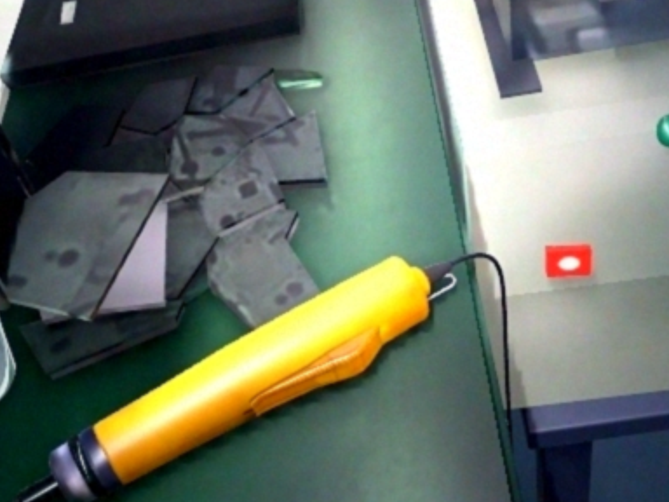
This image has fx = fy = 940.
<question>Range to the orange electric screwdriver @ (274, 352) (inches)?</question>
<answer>Roughly 17.2 in</answer>
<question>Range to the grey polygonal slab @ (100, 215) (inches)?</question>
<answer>Roughly 16.2 in</answer>
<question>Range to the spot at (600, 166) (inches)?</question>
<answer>Roughly 22.4 in</answer>
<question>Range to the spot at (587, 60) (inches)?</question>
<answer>Roughly 23.4 in</answer>
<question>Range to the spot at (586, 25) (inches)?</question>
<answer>Roughly 23.0 in</answer>
